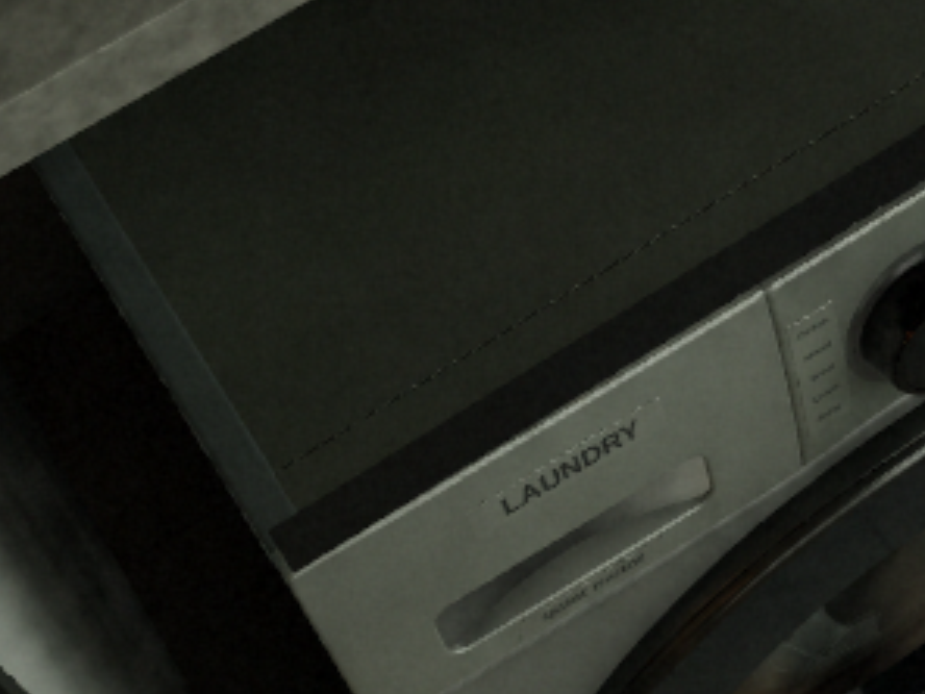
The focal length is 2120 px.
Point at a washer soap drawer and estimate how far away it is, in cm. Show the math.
Pixel: (451, 573)
Endpoints: (322, 643), (787, 386)
Apparent span = √((787 - 322)² + (643 - 386)²) = 531 px
True span ≈ 23.0 cm
Distance from the camera = focal length · true span / apparent span = 2120 · 23.0 / 531 = 91.8 cm
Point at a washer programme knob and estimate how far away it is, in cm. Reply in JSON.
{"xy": [920, 357], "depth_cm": 91.6}
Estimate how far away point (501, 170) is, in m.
0.920
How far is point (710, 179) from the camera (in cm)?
90.5
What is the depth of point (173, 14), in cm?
84.4
